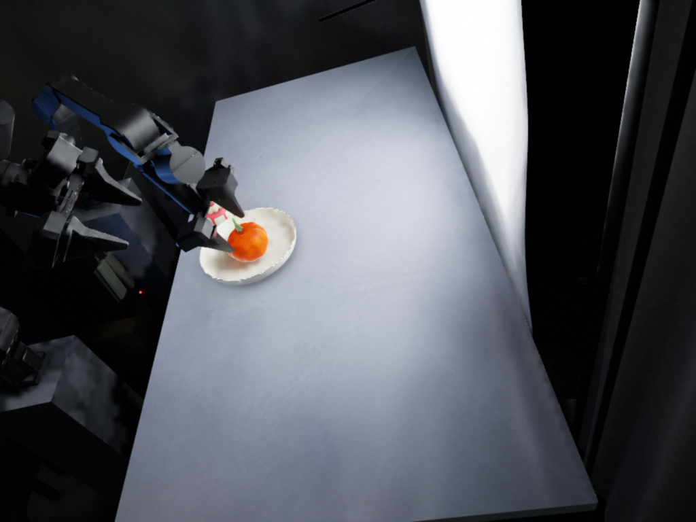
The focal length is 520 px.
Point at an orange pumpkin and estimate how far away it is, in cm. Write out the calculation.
Pixel: (256, 243)
Opposite edges: (228, 237), (267, 246)
Size in the image = sqrt((267 - 228)^2 + (246 - 237)^2) = 40 px
Physical size ≈ 7.5 cm
Depth = focal length * physical size / size in the image = 520 * 7.5 / 40 = 97.5 cm
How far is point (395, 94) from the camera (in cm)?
129.3
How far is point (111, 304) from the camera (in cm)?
135.1
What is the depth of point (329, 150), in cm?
119.1
